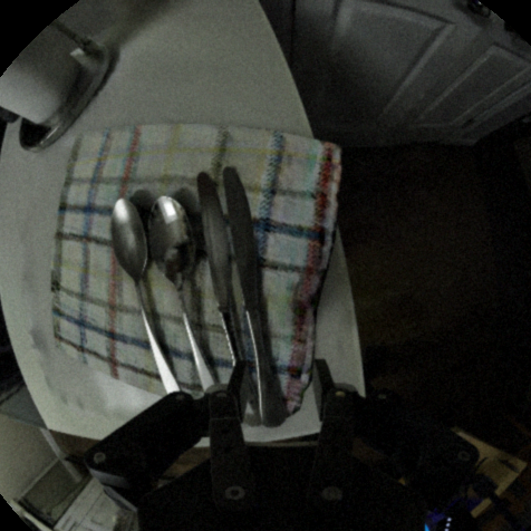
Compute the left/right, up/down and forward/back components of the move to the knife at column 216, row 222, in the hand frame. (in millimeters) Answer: Left: 48 mm, up: 100 mm, forward: 41 mm
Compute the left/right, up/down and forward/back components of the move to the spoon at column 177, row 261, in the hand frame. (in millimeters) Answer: Left: 81 mm, up: 71 mm, forward: 39 mm
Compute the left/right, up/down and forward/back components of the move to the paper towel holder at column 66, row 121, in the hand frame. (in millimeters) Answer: Left: 247 mm, up: 245 mm, forward: 38 mm
